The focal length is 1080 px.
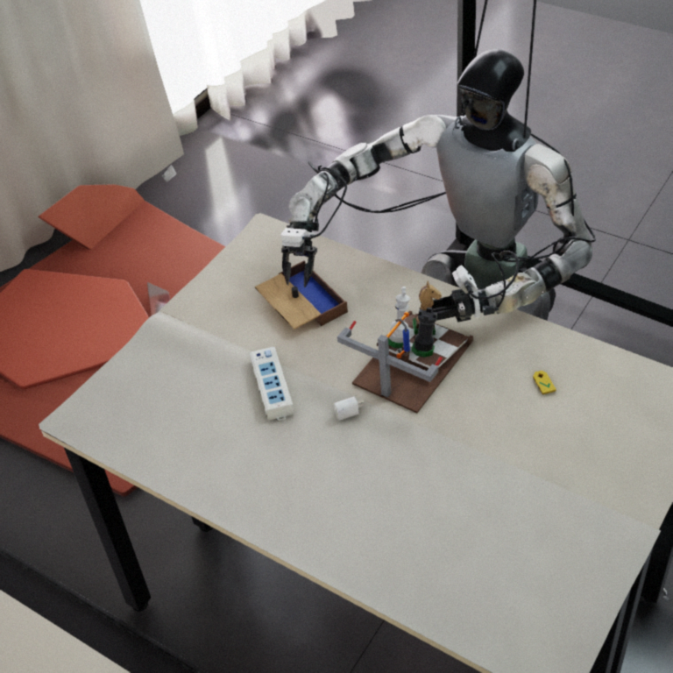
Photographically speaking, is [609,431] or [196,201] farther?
[196,201]

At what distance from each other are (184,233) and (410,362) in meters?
1.739

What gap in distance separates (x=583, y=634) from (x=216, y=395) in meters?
0.896

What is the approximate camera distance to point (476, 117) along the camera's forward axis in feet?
7.438

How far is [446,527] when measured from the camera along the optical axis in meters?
2.026

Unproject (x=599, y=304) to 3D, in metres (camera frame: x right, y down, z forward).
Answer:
(0.847, -0.103, 3.484)

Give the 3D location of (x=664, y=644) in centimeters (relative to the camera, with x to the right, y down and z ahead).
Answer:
(80.6, 75.7, 266.1)

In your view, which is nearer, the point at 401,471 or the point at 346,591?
the point at 346,591

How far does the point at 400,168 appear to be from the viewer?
4.051 meters

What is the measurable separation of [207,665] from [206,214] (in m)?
1.779

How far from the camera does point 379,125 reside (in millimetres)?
4251

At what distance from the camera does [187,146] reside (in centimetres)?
424.7

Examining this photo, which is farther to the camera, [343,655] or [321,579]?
[343,655]

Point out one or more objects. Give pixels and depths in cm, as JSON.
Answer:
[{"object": "rook", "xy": [426, 343], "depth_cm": 225.3}, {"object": "tilted chessboard stand", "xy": [394, 379], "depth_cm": 228.2}, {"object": "power strip", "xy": [270, 387], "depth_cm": 225.4}]

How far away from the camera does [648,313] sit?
326.9 cm

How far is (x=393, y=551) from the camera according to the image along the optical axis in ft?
6.552

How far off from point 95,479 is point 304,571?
657 millimetres

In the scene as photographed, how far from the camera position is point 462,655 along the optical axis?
1.844m
